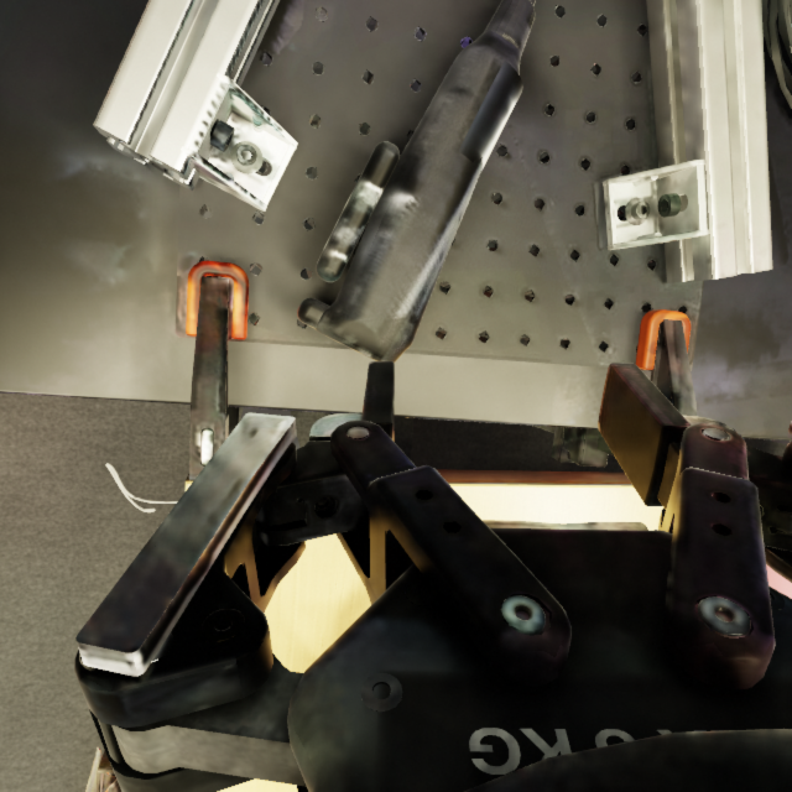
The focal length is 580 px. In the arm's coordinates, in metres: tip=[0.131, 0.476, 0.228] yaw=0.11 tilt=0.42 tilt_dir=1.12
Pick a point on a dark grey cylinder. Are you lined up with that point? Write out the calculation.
Dark grey cylinder: at (489, 81)
Spot straight below the gripper: (398, 358)
Offset right in the picture ~ 0.040 m
Offset up in the picture ~ 0.132 m
Picture right, in the arm's axes = (cos(yaw), sin(yaw)) = (cos(0.11), sin(0.11)) = (0.994, 0.110)
Picture up, in the arm's axes = (-sin(yaw), cos(yaw)) = (-0.110, 0.994)
Move = offset right * picture right + offset up * picture up = 0.040 * (0.994, 0.110) + 0.132 * (-0.110, 0.994) = (0.025, 0.136) m
Goal = tip + move = (0.131, 0.476) + (0.025, 0.136) = (0.156, 0.612) m
Length of the move = sqrt(0.025**2 + 0.136**2) = 0.138 m
Lined up (within 0.02 m)? 0.138 >= 0.02, so no
